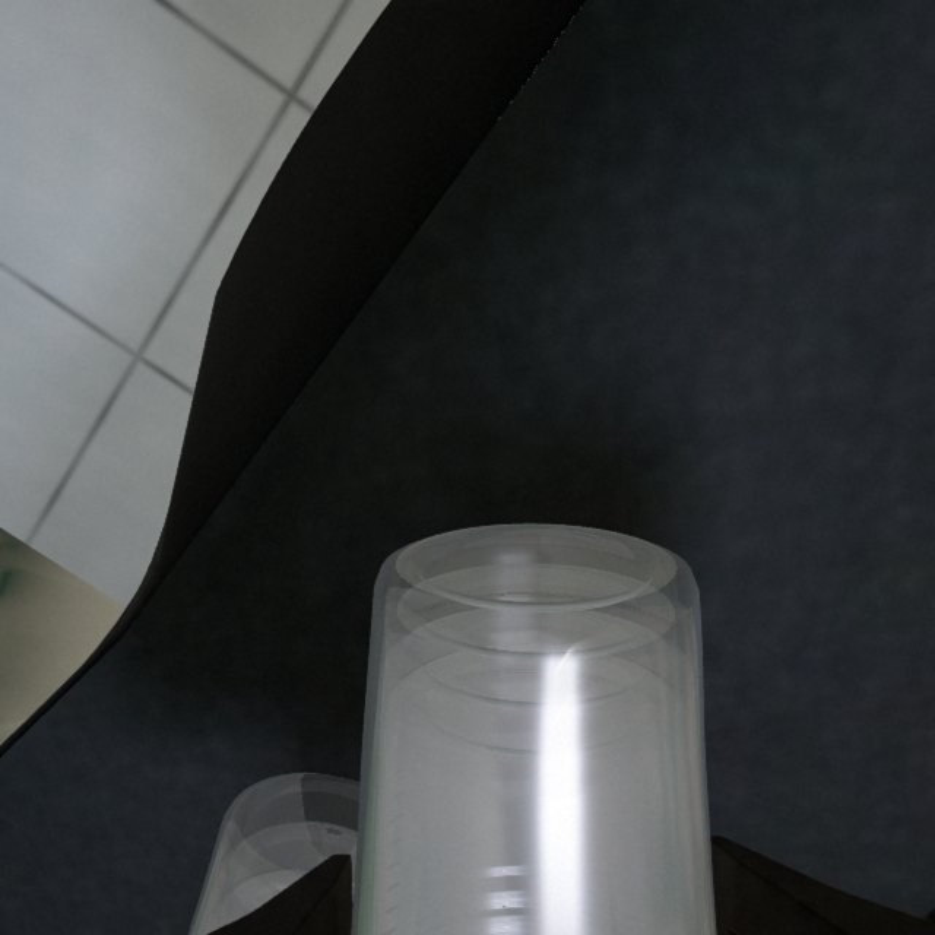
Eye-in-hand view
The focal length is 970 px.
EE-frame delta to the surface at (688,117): 26mm right, 115mm up, 29mm forward
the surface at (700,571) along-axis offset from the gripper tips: 44mm
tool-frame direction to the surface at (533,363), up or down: up
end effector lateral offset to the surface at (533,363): 3mm right
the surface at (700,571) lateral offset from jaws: 35mm right
